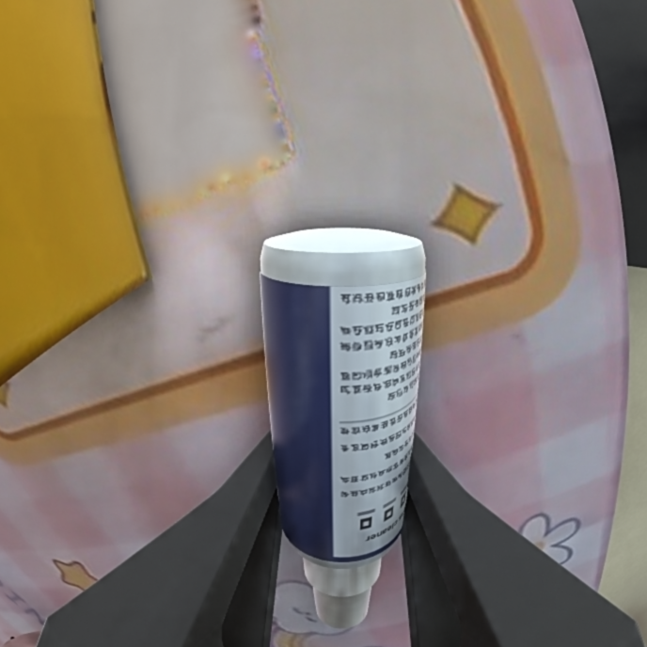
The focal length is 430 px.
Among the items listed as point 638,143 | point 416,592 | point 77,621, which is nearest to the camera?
point 77,621

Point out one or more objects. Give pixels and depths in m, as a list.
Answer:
- white blue bottle (343, 407): 0.075 m

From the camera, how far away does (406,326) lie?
7.4 centimetres

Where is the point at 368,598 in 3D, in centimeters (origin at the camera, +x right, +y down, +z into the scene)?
(1.3, 8.2, 11.0)

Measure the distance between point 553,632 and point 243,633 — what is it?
0.224 feet

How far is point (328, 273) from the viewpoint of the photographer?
67 millimetres

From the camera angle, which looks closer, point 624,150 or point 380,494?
point 380,494

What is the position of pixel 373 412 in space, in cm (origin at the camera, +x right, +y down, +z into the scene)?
(0.9, 1.6, 7.6)

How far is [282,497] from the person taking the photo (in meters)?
0.092

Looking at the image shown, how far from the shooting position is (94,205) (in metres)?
0.078

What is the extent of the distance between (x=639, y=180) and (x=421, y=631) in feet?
2.357

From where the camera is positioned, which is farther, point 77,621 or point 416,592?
point 416,592

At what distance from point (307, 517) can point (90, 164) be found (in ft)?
0.291

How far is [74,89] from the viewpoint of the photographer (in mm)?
71

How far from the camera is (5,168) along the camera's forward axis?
51 mm

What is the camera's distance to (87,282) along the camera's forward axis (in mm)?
73

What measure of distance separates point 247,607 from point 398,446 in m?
0.050

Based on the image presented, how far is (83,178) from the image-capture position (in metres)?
0.074
